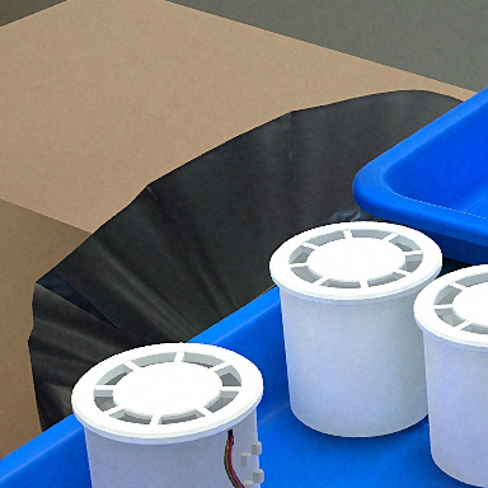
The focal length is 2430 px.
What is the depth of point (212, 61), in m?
1.923
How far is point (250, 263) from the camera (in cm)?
106.8
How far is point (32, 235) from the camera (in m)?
1.693
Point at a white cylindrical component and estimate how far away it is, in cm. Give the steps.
Pixel: (346, 374)
Edges: (355, 222), (355, 436)
Size in pixels = 436 − 222 = 214 px
Actual size ≈ 7.4 cm
Distance = focal length × actual size / size in pixels = 2430 × 7.4 / 214 = 84.0 cm
